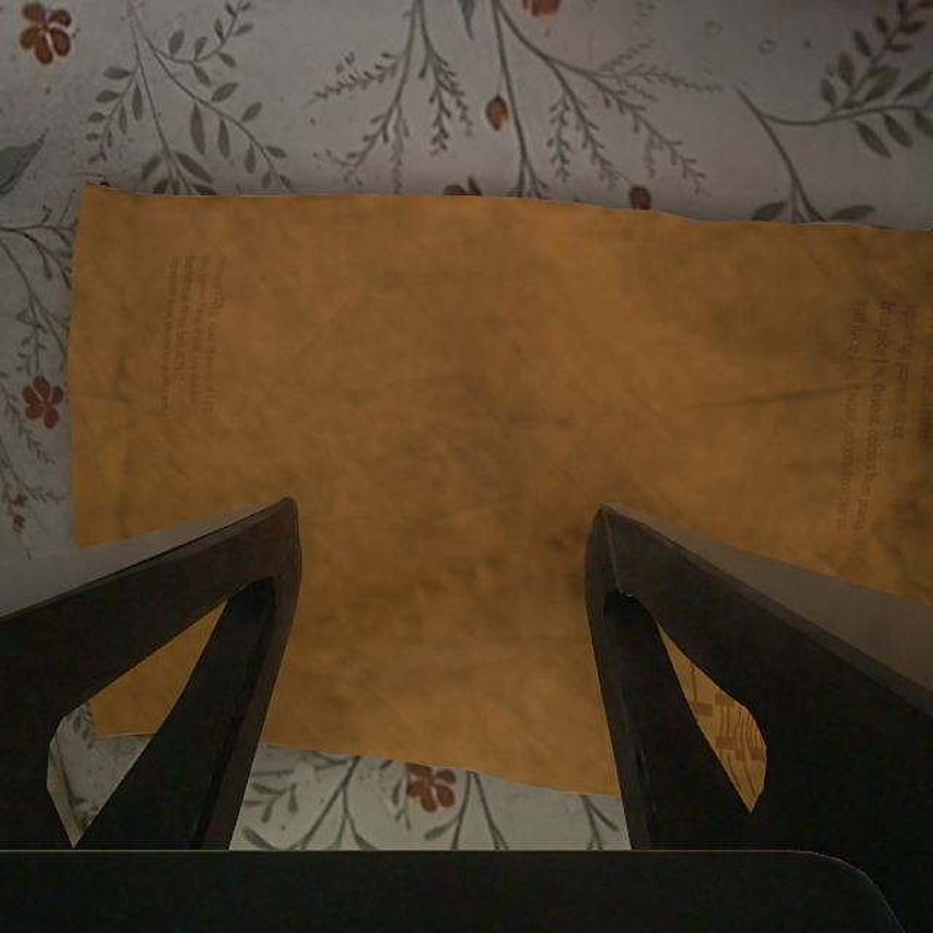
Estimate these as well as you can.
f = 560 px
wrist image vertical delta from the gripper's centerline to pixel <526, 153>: 6.5 cm up
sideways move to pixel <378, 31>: 2.0 cm left
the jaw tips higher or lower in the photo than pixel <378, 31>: lower
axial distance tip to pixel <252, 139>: 9.7 cm
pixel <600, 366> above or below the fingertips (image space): above
